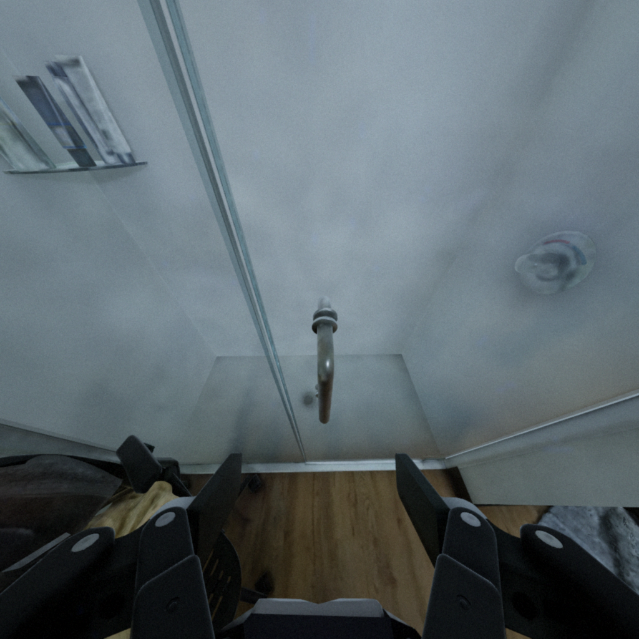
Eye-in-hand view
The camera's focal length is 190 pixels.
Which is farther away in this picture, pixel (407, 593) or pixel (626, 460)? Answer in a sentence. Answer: When pixel (407, 593) and pixel (626, 460) are compared by camera distance, the farther is pixel (407, 593).
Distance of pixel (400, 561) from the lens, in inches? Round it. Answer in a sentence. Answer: Judging by eye, pixel (400, 561) is 32 inches from the camera.
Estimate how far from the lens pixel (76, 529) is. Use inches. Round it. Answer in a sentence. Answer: The camera sees pixel (76, 529) at a depth of 17 inches.
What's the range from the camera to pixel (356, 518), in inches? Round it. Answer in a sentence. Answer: The camera is separated from pixel (356, 518) by 35 inches.
